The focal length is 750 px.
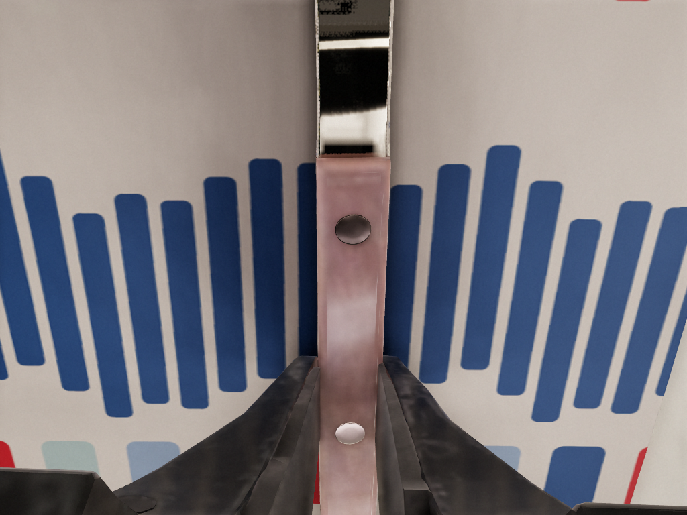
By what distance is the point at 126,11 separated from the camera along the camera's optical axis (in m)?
0.118

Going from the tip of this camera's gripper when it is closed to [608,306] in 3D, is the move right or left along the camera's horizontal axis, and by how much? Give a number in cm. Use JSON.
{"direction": "right", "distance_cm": 4.9}

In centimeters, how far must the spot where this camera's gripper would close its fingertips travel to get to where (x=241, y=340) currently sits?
2.3

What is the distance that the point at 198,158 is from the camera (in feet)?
0.429

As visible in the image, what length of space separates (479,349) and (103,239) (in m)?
0.075

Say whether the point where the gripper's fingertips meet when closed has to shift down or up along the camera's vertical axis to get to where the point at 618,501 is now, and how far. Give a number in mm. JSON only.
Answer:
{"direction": "down", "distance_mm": 38}

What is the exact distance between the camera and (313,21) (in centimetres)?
11.8

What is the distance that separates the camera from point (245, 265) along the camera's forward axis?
141 mm

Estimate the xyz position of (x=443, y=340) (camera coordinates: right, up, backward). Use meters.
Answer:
(0.020, -0.017, -0.149)

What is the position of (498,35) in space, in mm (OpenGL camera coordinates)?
(24, 35, -119)

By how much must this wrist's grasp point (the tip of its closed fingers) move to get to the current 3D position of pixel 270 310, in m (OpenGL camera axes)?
(-0.015, 0.007, -0.003)

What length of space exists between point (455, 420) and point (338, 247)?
0.057 m

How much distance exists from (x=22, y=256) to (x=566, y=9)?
0.105 meters

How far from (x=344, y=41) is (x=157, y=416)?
3.62 inches

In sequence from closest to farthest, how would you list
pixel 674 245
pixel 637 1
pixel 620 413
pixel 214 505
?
pixel 214 505 → pixel 637 1 → pixel 674 245 → pixel 620 413

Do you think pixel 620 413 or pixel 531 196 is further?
pixel 620 413

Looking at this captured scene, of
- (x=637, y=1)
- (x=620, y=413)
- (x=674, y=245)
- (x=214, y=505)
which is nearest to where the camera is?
(x=214, y=505)

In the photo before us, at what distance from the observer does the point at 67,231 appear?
13.8cm

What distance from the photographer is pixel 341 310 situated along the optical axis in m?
0.129

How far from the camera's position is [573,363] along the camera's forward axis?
0.151 m

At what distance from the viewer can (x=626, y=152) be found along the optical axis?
128 mm

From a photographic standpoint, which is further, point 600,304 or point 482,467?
point 600,304

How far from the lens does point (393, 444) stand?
0.326 feet

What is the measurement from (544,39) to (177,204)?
68mm

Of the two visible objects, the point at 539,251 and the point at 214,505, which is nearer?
the point at 214,505

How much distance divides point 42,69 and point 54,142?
13mm

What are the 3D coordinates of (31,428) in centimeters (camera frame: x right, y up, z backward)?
(-6.7, -3.7, -16.2)
